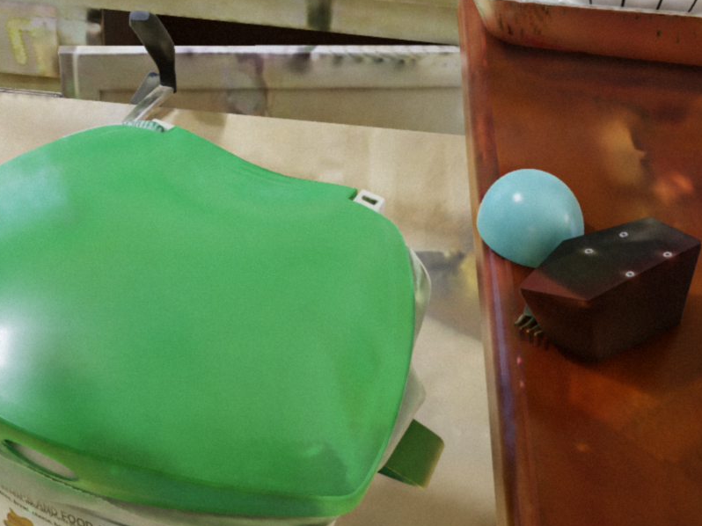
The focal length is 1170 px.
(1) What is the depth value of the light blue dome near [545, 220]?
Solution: Around 72.1 centimetres
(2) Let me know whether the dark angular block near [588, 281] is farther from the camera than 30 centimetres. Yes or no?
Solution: Yes
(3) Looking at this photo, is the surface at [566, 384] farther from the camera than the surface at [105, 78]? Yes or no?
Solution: No
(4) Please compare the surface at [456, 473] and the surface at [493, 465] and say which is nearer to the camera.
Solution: The surface at [493, 465]
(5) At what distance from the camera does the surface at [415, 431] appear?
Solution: Around 59.2 centimetres
